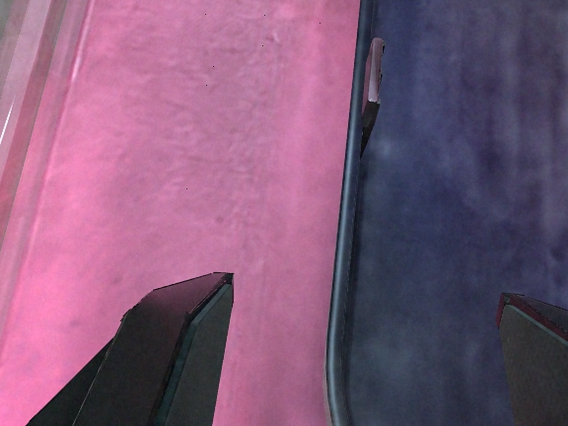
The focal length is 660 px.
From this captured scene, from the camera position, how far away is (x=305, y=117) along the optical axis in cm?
21.1

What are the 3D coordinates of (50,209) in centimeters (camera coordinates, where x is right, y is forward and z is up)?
(-7.1, 20.2, 0.1)

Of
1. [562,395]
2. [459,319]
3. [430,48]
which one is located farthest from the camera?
[430,48]

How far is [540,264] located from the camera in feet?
0.630

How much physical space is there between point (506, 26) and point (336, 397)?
0.139 m

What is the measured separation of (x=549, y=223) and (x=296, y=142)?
7.9 centimetres

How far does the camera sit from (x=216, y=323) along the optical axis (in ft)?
0.294

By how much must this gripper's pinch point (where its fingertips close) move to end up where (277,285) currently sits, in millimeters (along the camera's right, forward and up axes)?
(-15, 89, -8)

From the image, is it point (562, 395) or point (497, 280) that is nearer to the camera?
point (562, 395)

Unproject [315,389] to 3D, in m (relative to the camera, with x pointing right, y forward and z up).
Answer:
(0.009, 0.187, -0.049)

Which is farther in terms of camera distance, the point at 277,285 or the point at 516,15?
the point at 516,15

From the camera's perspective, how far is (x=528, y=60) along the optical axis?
21.1 cm

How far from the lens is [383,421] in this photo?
17.9cm

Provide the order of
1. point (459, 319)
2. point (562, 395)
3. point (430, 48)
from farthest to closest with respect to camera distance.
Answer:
1. point (430, 48)
2. point (459, 319)
3. point (562, 395)

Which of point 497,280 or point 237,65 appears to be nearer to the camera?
point 497,280

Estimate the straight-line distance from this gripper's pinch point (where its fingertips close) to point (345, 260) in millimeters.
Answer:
41

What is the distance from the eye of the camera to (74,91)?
8.40 inches

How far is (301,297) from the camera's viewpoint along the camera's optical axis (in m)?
0.194

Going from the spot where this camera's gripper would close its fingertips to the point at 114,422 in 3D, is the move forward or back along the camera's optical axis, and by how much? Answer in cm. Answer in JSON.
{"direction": "back", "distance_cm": 4.5}

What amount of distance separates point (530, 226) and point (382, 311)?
0.051 metres

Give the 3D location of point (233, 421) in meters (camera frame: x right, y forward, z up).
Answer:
(-0.014, 0.184, -0.058)

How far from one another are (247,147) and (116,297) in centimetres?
6.0

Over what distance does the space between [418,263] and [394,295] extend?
1.2cm

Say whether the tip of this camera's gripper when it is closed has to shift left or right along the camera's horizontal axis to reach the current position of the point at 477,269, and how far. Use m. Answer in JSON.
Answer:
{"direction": "right", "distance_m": 0.043}

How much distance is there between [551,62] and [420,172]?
57 millimetres

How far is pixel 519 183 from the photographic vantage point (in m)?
0.199

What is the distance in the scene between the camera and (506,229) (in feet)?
0.640
